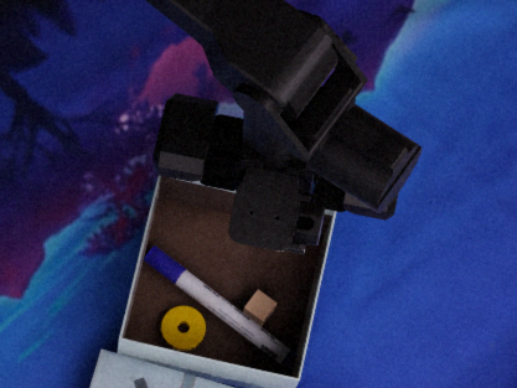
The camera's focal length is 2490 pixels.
Prompt: how far away is the yellow disc from the camera in this shot
(a) 1.32 metres (b) 2.01 metres
Response: b

Prompt: How wide should I open the fingers to get around the yellow disc?
Response: 0.04 metres

Prompt: Depth reading at the wooden cube?
(a) 2.01 metres (b) 6.79 metres (c) 3.69 metres
Response: a

